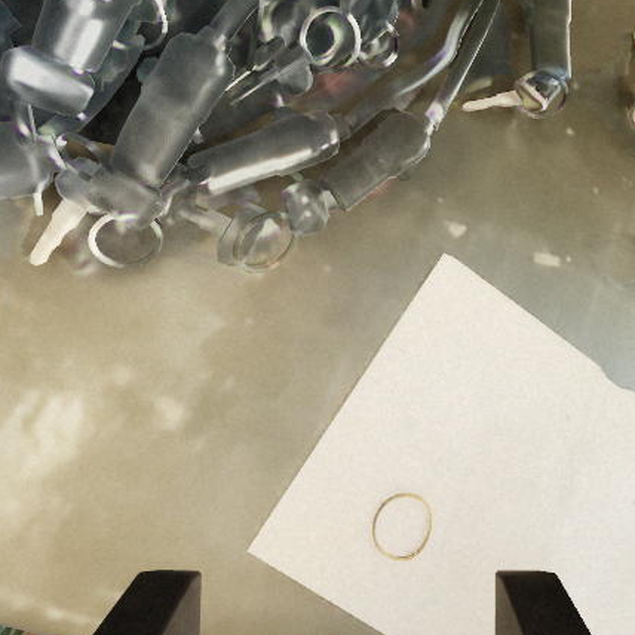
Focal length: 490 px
Judge whether the spot at x=307, y=43 lies more than 50 cm away from the camera.
No.
Which one is less deep in the scene, the spot at x=386, y=344 or the dark gray cylinder located at x=165, y=135?
It's the dark gray cylinder located at x=165, y=135.
How far does the spot at x=386, y=344 sit from the dark gray cylinder located at x=165, y=135, in centimeters?
12.4 cm
How far does the camera sit from the spot at x=109, y=193, in centimeters?
The spot at x=109, y=193 sits about 17.2 cm away.
